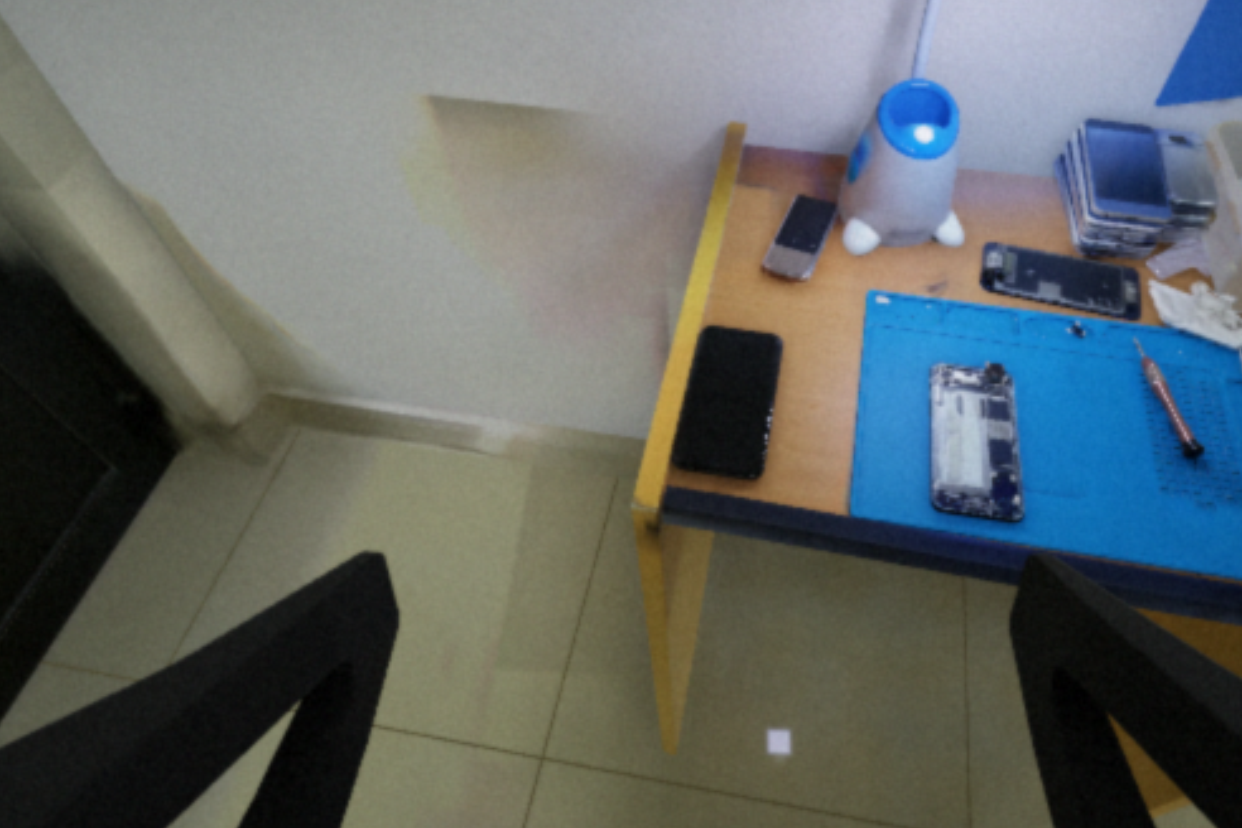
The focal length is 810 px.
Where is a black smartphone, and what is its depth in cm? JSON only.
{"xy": [723, 397], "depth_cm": 63.5}
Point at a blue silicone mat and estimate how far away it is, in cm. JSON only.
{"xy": [1238, 508], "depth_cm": 58.4}
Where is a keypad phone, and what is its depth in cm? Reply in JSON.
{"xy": [788, 261], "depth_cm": 72.1}
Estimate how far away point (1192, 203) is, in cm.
71.2
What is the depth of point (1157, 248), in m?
0.75
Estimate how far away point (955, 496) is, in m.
0.59
